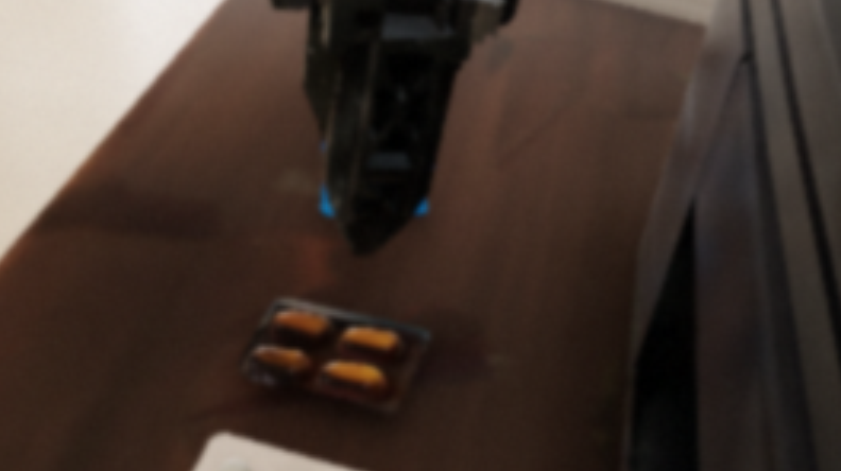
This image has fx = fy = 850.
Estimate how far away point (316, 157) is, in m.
0.356
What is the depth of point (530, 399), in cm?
27.4
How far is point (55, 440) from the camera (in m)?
0.254
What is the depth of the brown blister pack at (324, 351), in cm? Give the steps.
Physical size ≈ 5.5 cm
Edge pixels: (255, 334), (413, 373)
Size in the image = sqrt((413 - 255)^2 + (373 - 334)^2) = 163 px
Distance from the camera = focal length * physical size / size in the image = 850 * 5.5 / 163 = 28.7 cm
